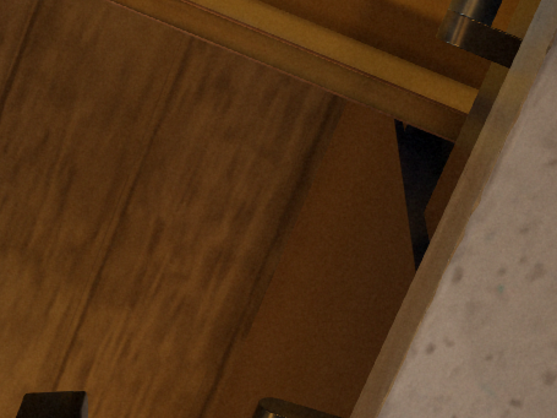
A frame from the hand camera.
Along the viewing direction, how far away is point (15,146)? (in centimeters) Approximately 126.1 cm
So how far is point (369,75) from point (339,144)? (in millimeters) Approximately 493 mm
